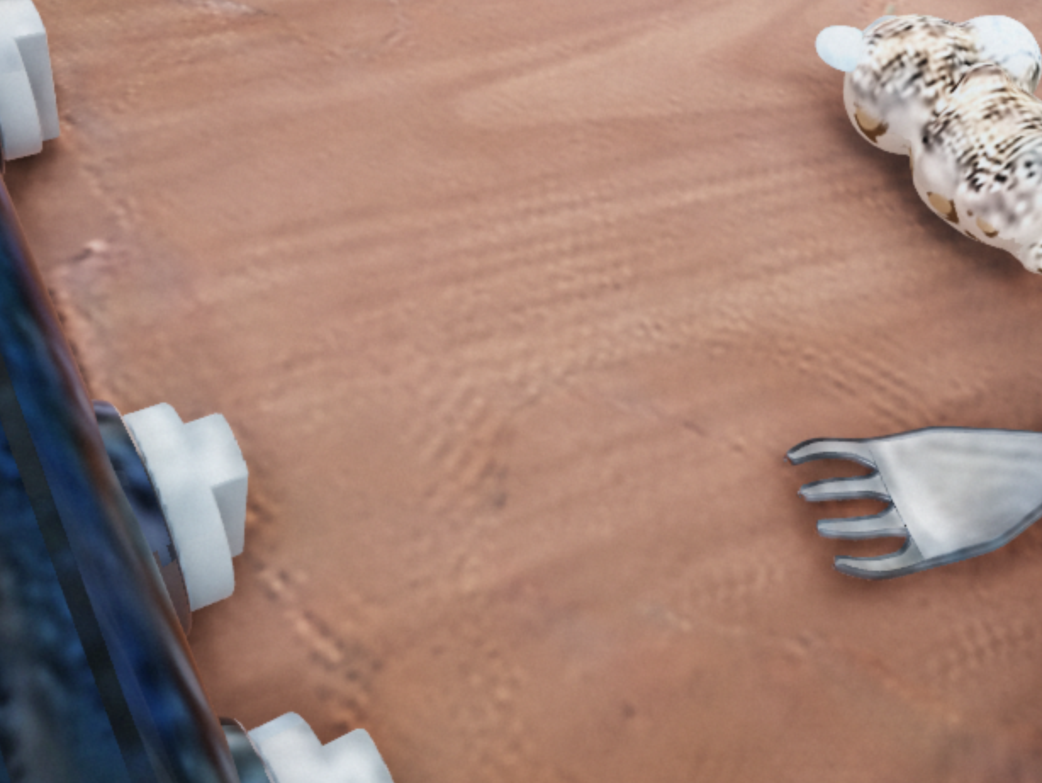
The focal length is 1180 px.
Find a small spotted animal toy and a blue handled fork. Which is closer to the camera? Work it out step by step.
Small spotted animal toy: at (974, 167), depth ≈ 23.3 cm
Blue handled fork: at (991, 505), depth ≈ 20.3 cm
Depths: 20.3 < 23.3
Closer to the camera: blue handled fork
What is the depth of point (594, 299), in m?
0.223
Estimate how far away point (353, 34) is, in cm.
25.8
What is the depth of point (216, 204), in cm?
22.1
